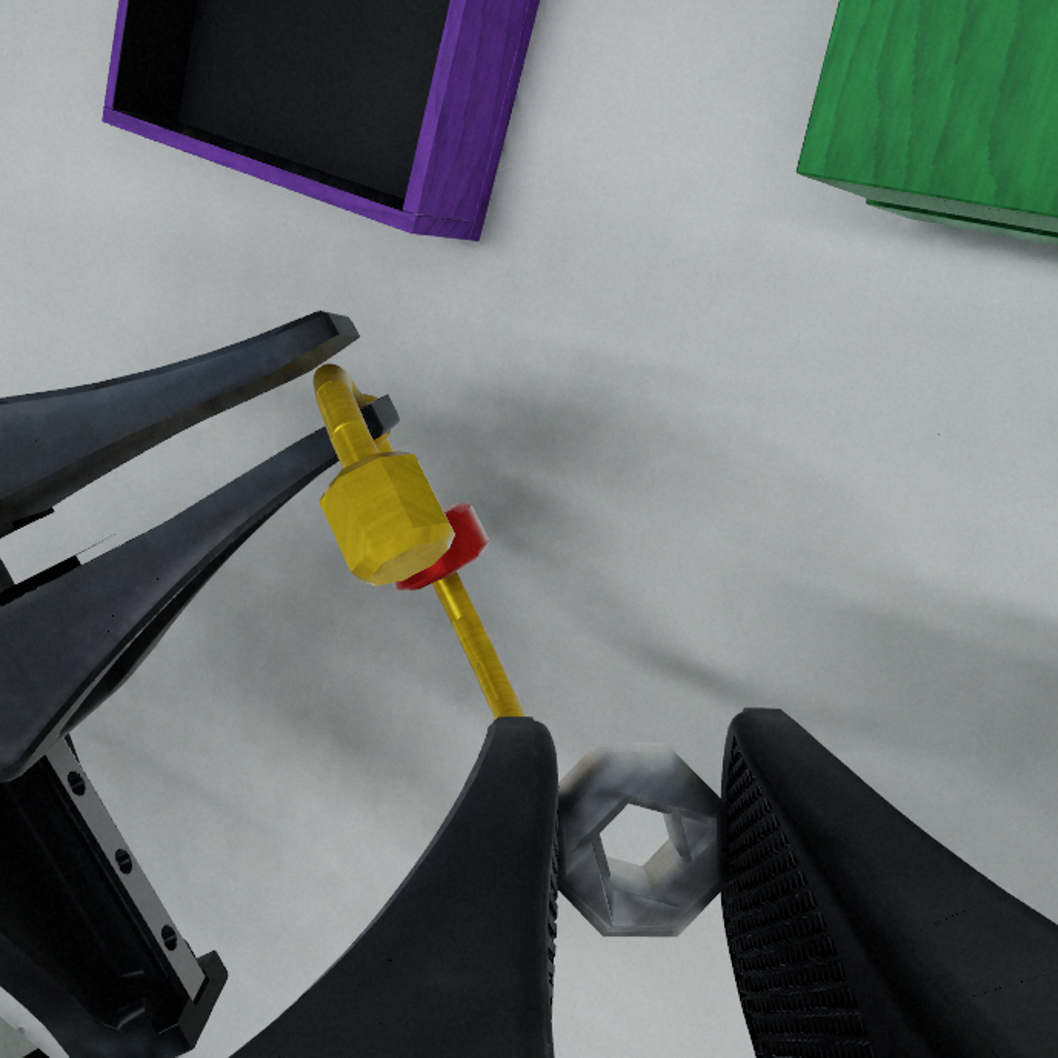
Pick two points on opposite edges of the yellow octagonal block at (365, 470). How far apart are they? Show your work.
Real size: about 1.1 cm
Opposite edges: (324, 491), (404, 452)
Size in the image = sqrt((404 - 324)^2 + (491 - 452)^2) = 89 px
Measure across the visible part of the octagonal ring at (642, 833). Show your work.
Real size: about 1.9 cm
Opposite edges: (642, 743), (642, 936)
Size in the image = 936 - 743 = 193 px
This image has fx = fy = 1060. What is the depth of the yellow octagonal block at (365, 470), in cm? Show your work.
Distance from the camera = focal length * real size / size in the image = 1060 * 1.1 / 89 = 13.1 cm
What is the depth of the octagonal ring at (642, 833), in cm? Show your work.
Distance from the camera = focal length * real size / size in the image = 1060 * 1.9 / 193 = 10.4 cm
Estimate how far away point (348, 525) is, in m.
0.126
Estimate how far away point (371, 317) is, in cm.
25.7
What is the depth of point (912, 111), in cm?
12.6
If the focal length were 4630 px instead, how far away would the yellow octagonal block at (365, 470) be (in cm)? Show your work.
Distance from the camera = focal length * real size / size in the image = 4630 * 1.1 / 89 = 57.2 cm
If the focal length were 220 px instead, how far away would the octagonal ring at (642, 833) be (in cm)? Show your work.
Distance from the camera = focal length * real size / size in the image = 220 * 1.9 / 193 = 2.2 cm
